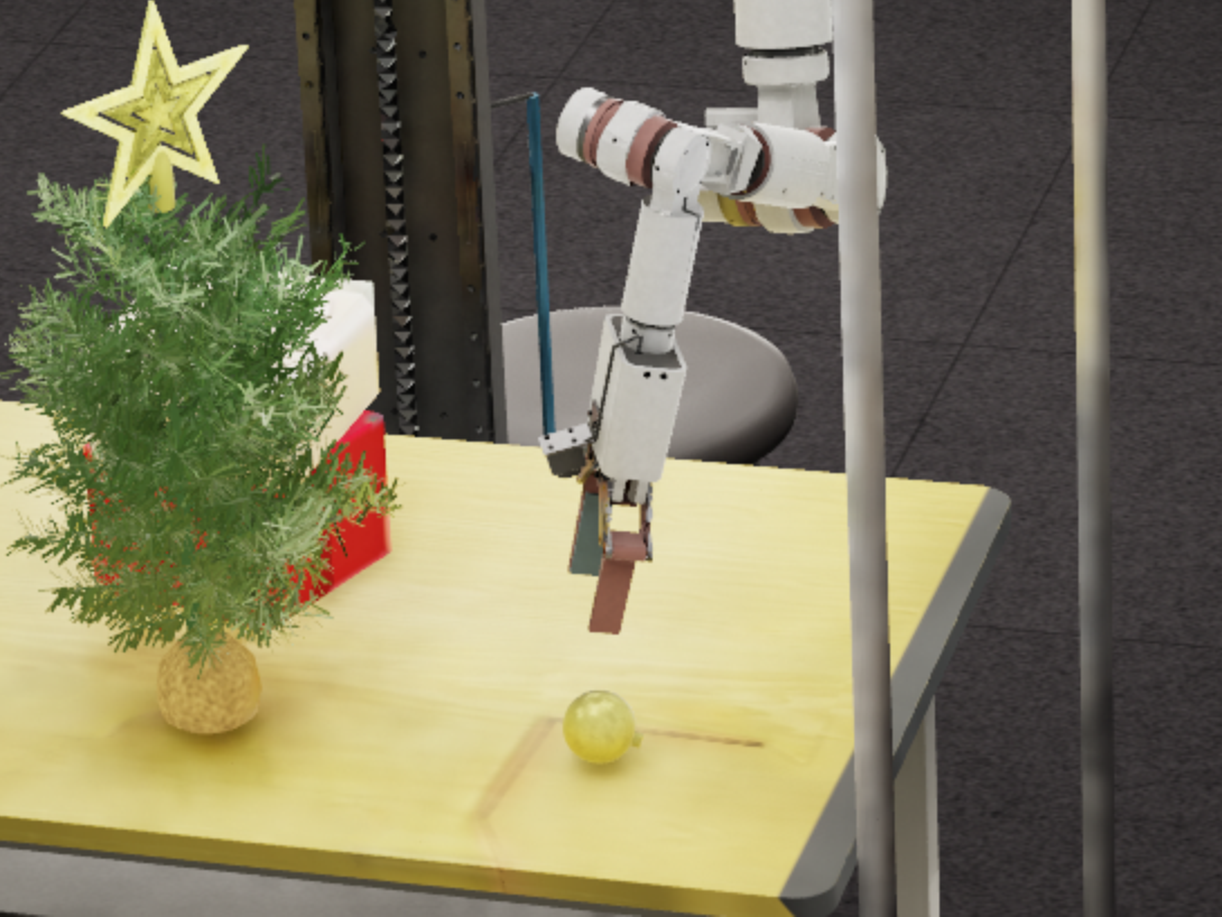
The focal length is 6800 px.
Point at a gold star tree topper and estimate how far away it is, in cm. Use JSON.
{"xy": [164, 110], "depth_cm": 441.9}
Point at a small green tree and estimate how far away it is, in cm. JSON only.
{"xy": [133, 442], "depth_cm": 444.8}
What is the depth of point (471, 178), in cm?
515.8
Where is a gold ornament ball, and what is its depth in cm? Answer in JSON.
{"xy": [597, 718], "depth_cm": 450.4}
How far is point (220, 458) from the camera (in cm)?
446.9
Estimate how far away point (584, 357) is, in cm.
577.0
